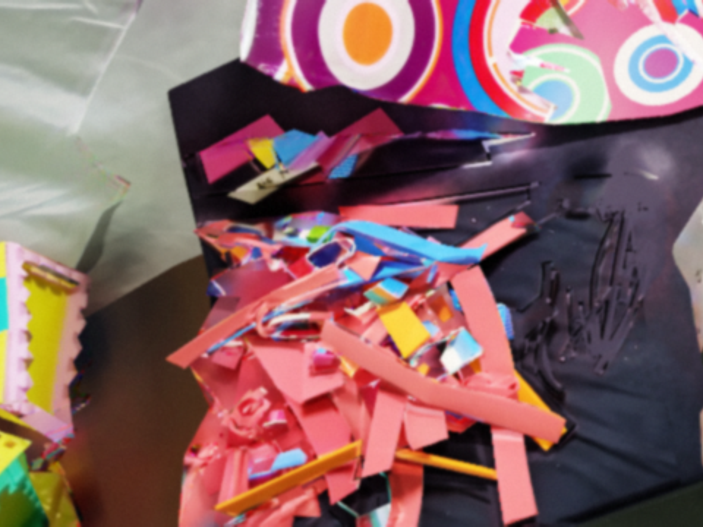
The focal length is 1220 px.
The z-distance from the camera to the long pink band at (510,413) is 93.6 centimeters.
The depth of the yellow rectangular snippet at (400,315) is 99.9 centimeters.
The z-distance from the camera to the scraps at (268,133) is 116.3 centimeters.
